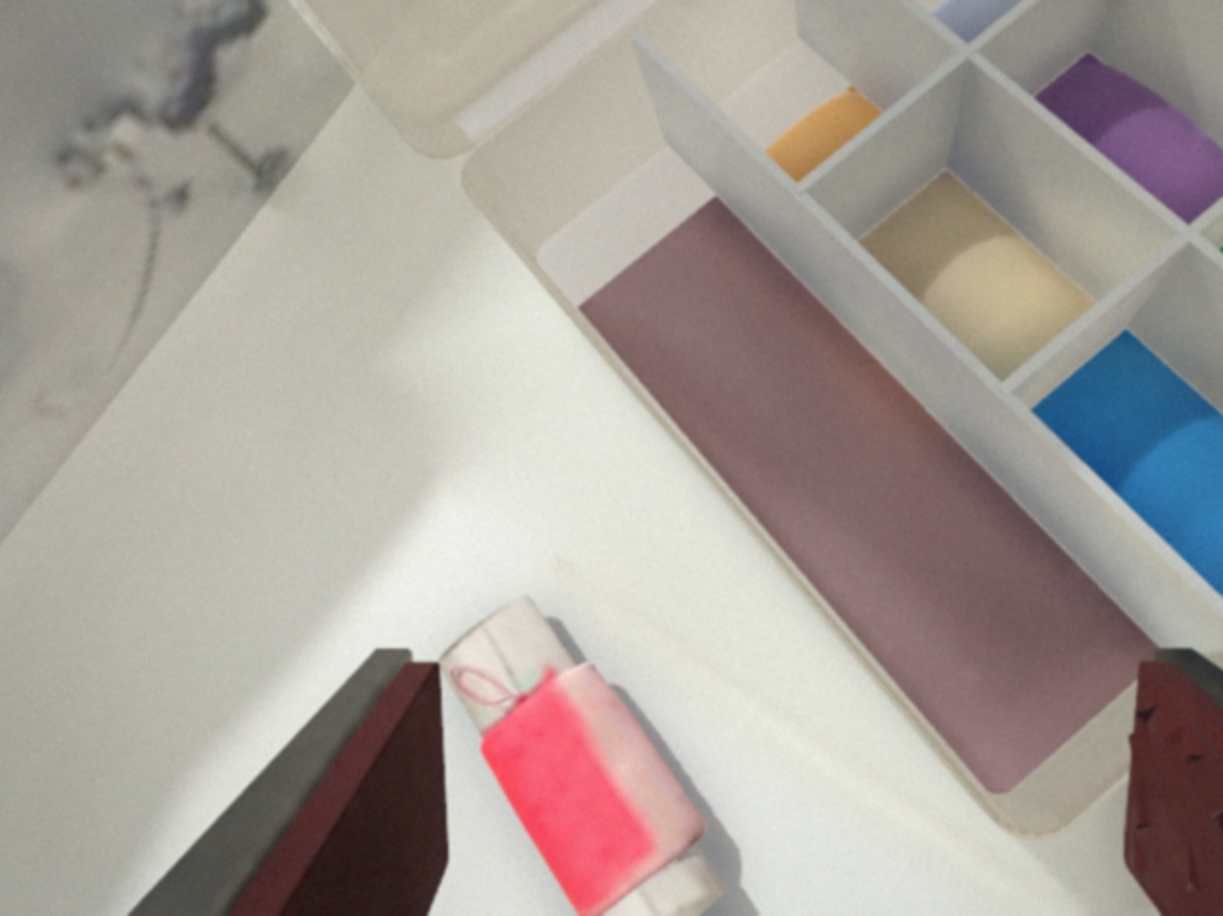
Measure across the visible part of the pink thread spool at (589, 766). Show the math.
Real span ~ 2.2 cm
Opposite edges: (515, 813), (644, 733)
Span in pixels = sqrt((644 - 515)**2 + (813 - 733)**2) = 152 px
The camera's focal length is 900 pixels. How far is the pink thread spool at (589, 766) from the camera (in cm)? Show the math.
Depth = focal length * real span / span in pixels = 900 * 2.2 / 152 = 13.0 cm
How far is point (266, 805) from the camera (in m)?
0.061
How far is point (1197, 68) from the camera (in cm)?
14.1
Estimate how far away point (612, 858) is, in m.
0.124
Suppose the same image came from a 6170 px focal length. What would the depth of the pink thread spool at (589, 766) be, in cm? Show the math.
Depth = focal length * real span / span in pixels = 6170 * 2.2 / 152 = 89.3 cm
